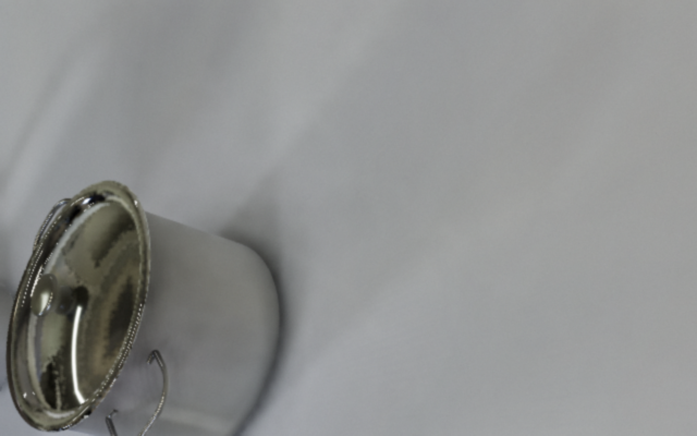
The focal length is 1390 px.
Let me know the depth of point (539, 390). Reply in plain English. Point (539, 390) is at a depth of 44 centimetres.
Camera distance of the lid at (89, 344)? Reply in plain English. The lid at (89, 344) has a depth from the camera of 51 centimetres.
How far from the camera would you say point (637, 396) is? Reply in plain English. The distance from the camera to point (637, 396) is 42 centimetres.
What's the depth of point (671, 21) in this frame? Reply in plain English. Seen from the camera, point (671, 21) lies at a depth of 45 centimetres.
